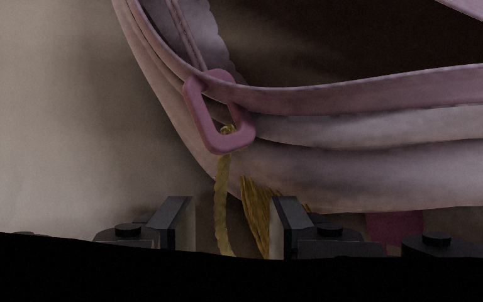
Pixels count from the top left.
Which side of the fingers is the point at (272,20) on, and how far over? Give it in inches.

right 0.6 inches

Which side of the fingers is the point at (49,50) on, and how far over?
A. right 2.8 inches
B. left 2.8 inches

B.

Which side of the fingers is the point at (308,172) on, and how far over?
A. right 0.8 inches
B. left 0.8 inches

A.

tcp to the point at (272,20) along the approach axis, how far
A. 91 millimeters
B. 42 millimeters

A.

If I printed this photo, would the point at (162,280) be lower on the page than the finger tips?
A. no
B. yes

B.

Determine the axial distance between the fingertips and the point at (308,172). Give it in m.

0.009 meters

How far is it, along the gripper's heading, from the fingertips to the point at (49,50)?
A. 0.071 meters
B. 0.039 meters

A.

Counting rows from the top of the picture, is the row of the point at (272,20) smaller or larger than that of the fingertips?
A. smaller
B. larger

A.

